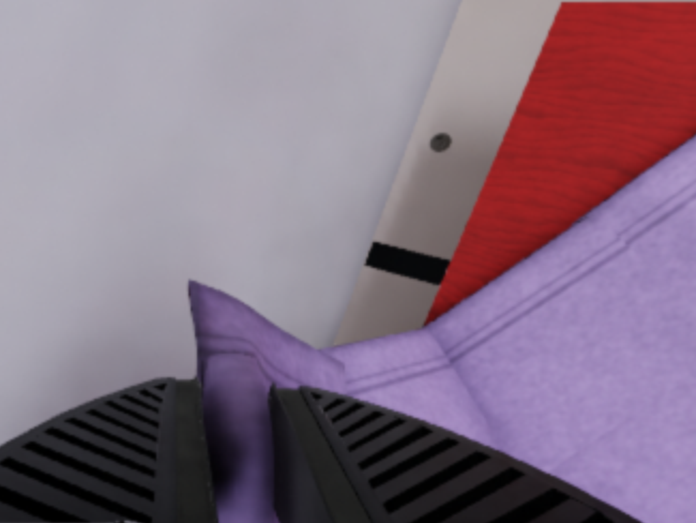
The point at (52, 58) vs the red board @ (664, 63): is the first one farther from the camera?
No.
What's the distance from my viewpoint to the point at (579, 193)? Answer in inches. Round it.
11 inches.
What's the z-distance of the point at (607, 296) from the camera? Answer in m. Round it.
0.26 meters.
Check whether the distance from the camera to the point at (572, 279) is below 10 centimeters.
No.
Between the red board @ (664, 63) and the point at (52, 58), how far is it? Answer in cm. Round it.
24 centimeters.
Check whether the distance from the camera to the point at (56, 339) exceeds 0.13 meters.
Yes.
